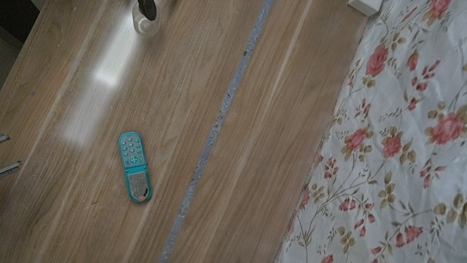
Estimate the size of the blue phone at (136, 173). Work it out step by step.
Actual size ≈ 16.0 cm
Edges: (129, 132), (142, 201)
Size in pixels = sqrt((142 - 129)^2 + (201 - 132)^2) = 70 px
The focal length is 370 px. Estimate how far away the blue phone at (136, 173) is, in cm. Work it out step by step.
Distance from the camera = focal length * actual size / size in pixels = 370 * 16.0 / 70 = 84.6 cm
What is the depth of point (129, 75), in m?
0.874
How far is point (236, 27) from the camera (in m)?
0.935
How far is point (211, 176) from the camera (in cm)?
91.3
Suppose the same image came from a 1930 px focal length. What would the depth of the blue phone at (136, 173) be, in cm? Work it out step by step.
Distance from the camera = focal length * actual size / size in pixels = 1930 * 16.0 / 70 = 441.1 cm
